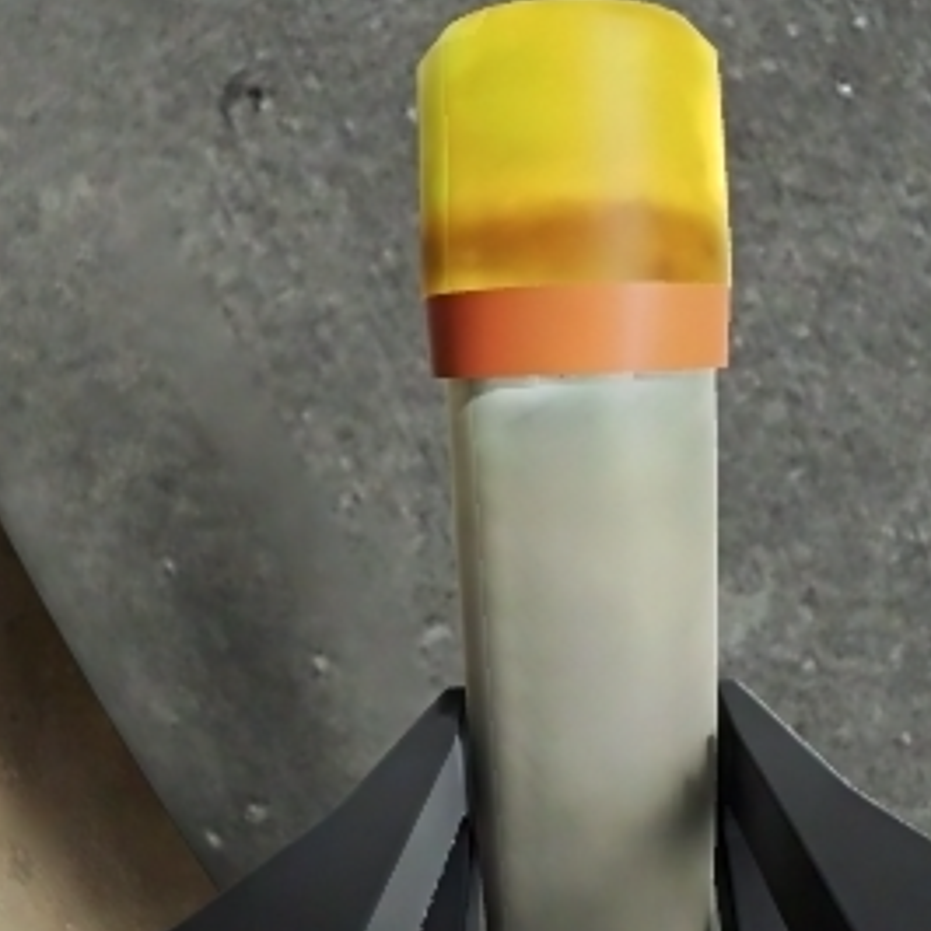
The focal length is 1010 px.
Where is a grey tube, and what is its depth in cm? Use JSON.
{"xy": [586, 862], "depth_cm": 9.4}
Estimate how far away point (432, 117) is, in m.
0.081
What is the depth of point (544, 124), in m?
0.075
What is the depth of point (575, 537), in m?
0.086
